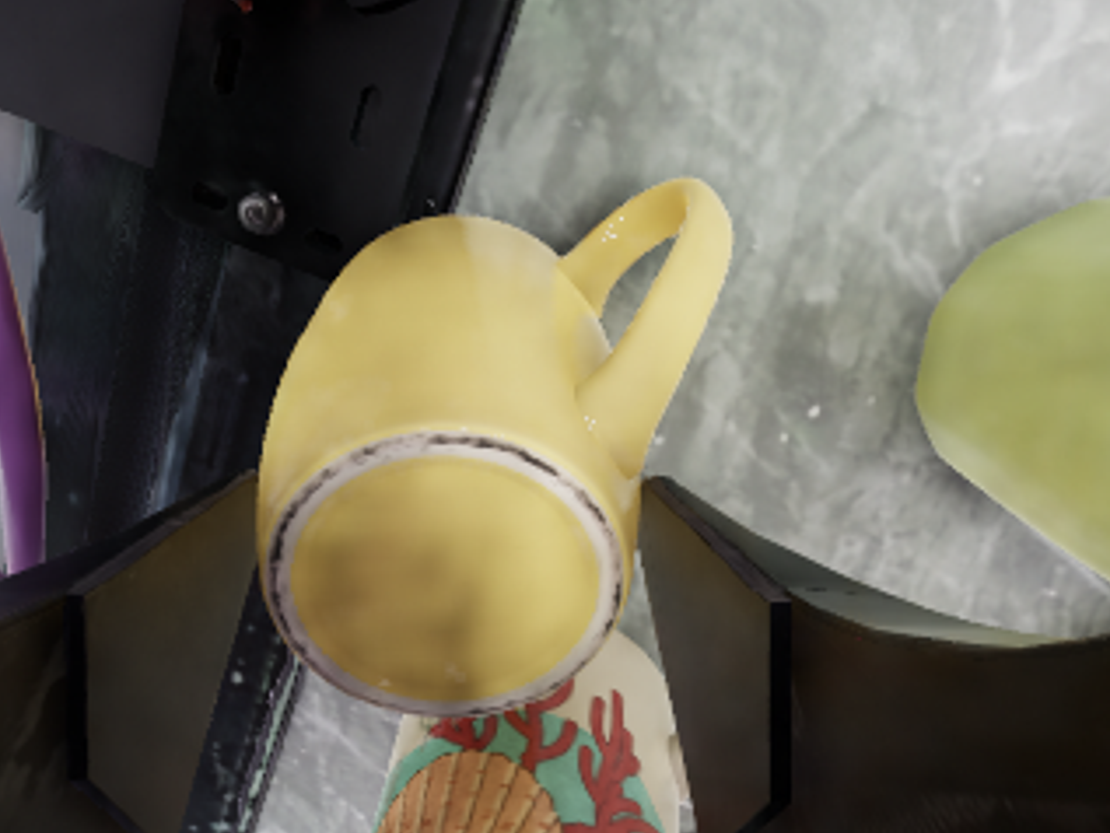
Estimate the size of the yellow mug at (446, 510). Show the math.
Physical size ≈ 10.6 cm
Opposite edges: (386, 709), (531, 235)
Size in the image = √((531 - 386)² + (709 - 235)²) = 496 px
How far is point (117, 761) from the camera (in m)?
0.093
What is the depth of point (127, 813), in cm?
9.7
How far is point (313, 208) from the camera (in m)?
0.188
